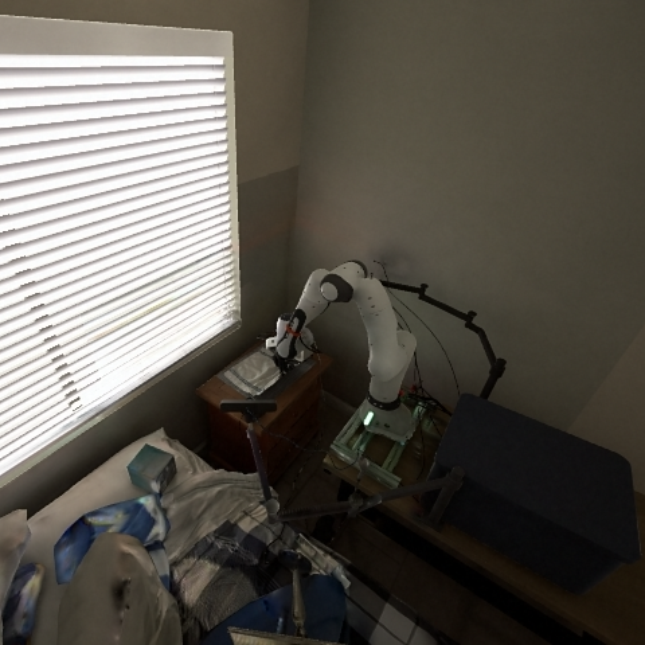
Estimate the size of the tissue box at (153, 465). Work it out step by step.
True span ≈ 15.6 cm
Edge pixels: (139, 487), (163, 451)
Apparent span = √((163 − 139)² + (487 − 451)²) = 43 px
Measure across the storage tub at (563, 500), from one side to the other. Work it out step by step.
True span ≈ 45.0 cm
Edge pixels: (515, 561), (567, 432)
Apparent span = √((567 − 515)² + (561 − 432)²) = 139 px
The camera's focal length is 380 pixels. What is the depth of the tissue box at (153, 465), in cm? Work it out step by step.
Depth = focal length × true span ÷ apparent span = 380 × 15.6 ÷ 43 = 137.9 cm
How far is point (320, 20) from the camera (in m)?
1.627
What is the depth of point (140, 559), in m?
1.034
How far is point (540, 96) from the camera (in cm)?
129.6
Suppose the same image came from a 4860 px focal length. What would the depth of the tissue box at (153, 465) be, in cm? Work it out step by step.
Depth = focal length × true span ÷ apparent span = 4860 × 15.6 ÷ 43 = 1763.2 cm
